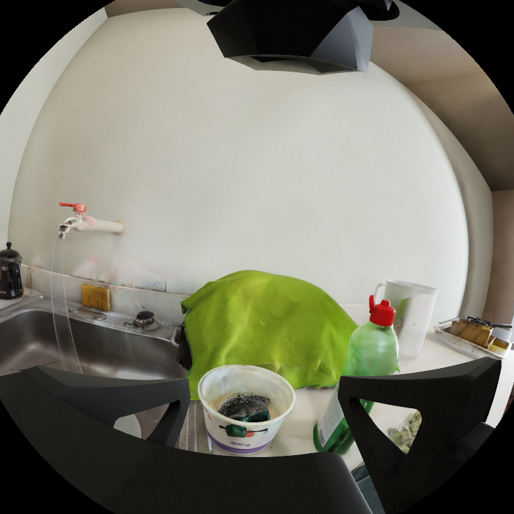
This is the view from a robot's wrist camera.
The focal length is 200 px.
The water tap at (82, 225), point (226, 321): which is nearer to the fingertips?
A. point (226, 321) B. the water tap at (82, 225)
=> A
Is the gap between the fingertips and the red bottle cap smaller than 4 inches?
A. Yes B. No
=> B
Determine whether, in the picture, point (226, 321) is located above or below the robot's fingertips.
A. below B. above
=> B
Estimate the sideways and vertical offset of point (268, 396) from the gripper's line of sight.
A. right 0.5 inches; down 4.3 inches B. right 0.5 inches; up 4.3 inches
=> A
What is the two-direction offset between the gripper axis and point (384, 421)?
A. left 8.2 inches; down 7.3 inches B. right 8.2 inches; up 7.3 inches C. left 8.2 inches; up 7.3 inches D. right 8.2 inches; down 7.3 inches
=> D
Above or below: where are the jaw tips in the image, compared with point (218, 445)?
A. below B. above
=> B
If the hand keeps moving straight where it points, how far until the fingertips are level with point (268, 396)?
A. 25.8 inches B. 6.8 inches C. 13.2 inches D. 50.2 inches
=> B
